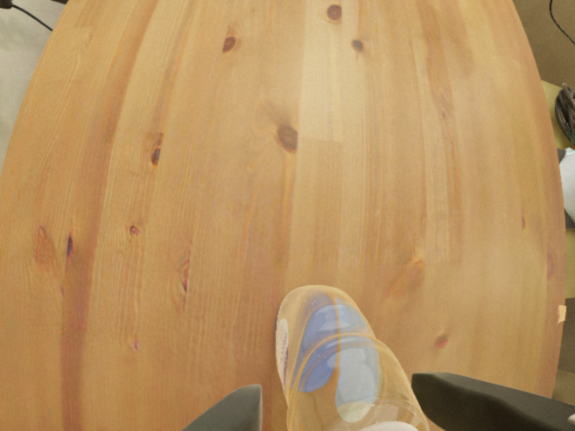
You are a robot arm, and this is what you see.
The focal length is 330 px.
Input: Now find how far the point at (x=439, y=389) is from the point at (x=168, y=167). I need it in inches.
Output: Roughly 11.7 in in a straight line.
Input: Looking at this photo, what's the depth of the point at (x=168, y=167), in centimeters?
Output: 31.2 cm, roughly.
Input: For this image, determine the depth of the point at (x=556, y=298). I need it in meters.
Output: About 0.313 m from the camera.
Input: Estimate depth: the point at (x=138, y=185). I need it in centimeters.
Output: I'd estimate 30.7 cm.
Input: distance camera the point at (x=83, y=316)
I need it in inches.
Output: Looks like 11.0 in.
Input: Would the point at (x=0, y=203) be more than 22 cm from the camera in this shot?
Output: yes
